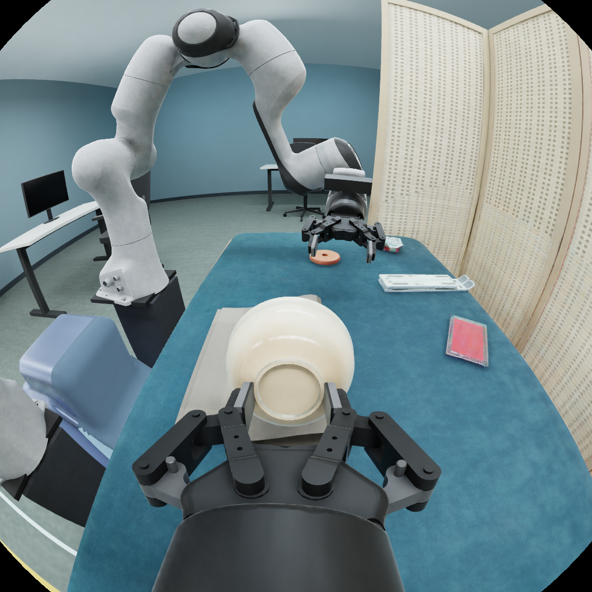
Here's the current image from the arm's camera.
the cream bowl @ [295, 338] depth (from camera):
18.4cm
measured depth of the orange ring toy @ [324, 258]:
73.3cm
farthest of the long white slotted bar @ [396, 286] and the red flat case @ [474, 349]:
the long white slotted bar
pixel [322, 477] observed depth:
8.2cm
pixel [539, 244]-pixel [499, 277] closer to camera:
pixel [539, 244]
spatial distance the long white slotted bar @ [396, 286] to the orange ring toy @ [324, 258]:
22.4cm
